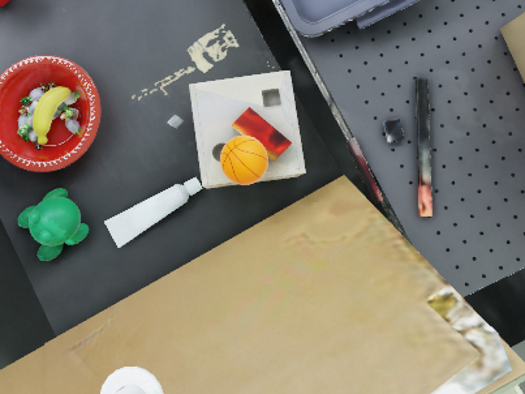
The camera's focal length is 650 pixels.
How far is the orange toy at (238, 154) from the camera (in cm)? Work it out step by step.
True size ~ 6.1 cm
Endpoints: (226, 142), (261, 177)
Apparent size = sqrt((261 - 226)**2 + (177 - 142)**2) = 49 px
Distance from the camera = focal length * true size / apparent size = 650 * 6.1 / 49 = 80.9 cm
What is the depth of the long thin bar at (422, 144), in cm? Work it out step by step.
True size ~ 18.9 cm
Endpoints: (421, 77), (425, 216)
Apparent size = sqrt((425 - 421)**2 + (216 - 77)**2) = 139 px
Distance from the camera = focal length * true size / apparent size = 650 * 18.9 / 139 = 88.4 cm
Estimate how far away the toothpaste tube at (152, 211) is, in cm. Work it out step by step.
True size ~ 14.4 cm
Endpoints: (111, 234), (192, 190)
Apparent size = sqrt((192 - 111)**2 + (234 - 190)**2) = 92 px
Distance from the camera = focal length * true size / apparent size = 650 * 14.4 / 92 = 101.7 cm
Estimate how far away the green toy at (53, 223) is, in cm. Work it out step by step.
True size ~ 7.5 cm
Endpoints: (33, 237), (77, 208)
Apparent size = sqrt((77 - 33)**2 + (237 - 208)**2) = 53 px
Distance from the camera = focal length * true size / apparent size = 650 * 7.5 / 53 = 92.0 cm
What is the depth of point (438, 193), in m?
0.884
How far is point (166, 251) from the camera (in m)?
0.984
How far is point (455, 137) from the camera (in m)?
0.893
